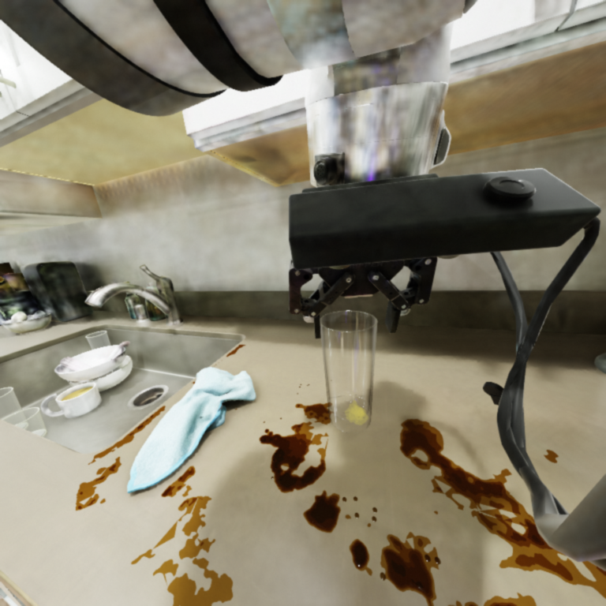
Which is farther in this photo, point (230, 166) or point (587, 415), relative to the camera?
point (230, 166)

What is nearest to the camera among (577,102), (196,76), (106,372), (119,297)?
(196,76)

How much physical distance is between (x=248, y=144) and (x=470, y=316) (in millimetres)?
658

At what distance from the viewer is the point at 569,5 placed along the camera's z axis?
0.608 feet

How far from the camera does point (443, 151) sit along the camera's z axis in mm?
175

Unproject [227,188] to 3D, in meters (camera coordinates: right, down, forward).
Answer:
(-0.251, -0.380, 0.692)

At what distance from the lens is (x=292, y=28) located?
60 millimetres

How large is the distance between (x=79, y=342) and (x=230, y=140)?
38.77 inches

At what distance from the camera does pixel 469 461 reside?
24.5cm

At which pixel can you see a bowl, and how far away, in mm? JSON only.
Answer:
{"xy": [99, 353], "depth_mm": 805}

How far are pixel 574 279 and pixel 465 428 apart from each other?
51.3cm

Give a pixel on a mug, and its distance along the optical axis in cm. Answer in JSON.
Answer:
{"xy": [76, 407], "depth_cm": 62.3}

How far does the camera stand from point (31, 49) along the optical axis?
0.385m

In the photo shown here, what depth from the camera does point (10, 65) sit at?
40.2 centimetres

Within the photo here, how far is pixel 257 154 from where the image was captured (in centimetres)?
40.2

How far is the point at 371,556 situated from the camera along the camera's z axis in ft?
0.587

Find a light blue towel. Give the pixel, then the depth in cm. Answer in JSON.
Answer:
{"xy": [199, 410], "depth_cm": 31.8}

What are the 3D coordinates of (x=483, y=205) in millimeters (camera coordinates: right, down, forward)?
(81, -44, 93)

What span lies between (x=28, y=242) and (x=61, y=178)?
28.53 inches

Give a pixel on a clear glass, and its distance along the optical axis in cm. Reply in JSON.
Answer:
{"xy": [349, 353], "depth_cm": 24.9}

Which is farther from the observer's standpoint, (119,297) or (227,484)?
(119,297)
